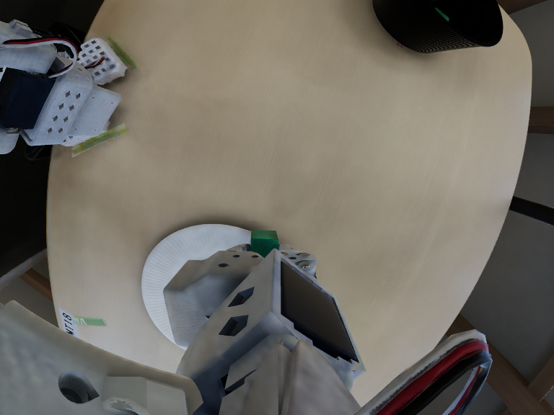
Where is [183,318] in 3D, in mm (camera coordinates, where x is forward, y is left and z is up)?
(88, 39, -47)

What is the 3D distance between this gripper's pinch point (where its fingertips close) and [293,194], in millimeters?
56

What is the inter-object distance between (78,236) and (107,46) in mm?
208

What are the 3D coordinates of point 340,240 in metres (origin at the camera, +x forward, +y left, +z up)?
(0.231, -0.063, -0.032)

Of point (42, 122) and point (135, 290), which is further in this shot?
point (135, 290)

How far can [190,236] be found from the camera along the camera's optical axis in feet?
0.69

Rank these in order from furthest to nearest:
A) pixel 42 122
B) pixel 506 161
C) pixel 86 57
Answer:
pixel 506 161
pixel 86 57
pixel 42 122

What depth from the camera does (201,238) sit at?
8.43 inches

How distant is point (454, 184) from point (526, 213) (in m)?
0.15

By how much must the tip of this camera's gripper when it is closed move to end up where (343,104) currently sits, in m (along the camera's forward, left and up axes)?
(0.014, -0.065, 0.125)

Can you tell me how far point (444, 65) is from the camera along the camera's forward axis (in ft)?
0.63

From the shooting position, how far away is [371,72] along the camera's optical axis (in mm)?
194

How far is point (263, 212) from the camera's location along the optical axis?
0.721 ft

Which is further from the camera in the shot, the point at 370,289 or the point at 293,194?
the point at 370,289

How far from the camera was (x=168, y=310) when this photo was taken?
8.8 cm

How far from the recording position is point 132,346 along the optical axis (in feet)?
0.83

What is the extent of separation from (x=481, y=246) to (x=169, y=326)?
42.1 cm

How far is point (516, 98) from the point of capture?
0.667 feet

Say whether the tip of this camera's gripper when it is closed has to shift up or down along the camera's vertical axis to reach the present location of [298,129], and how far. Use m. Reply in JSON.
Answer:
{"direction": "up", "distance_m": 0.100}

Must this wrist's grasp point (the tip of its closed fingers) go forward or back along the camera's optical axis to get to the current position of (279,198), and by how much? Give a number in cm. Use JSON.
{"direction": "forward", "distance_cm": 3.1}

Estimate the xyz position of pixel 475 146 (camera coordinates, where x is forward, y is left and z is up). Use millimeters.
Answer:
(217, -240, 74)

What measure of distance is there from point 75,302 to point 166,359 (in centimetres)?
15.1

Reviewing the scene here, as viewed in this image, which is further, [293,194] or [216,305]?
[293,194]

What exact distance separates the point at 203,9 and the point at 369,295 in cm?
35.1

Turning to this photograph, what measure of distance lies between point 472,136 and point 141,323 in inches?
18.28

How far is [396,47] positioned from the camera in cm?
18.8

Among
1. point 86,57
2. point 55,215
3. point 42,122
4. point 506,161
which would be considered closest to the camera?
point 42,122
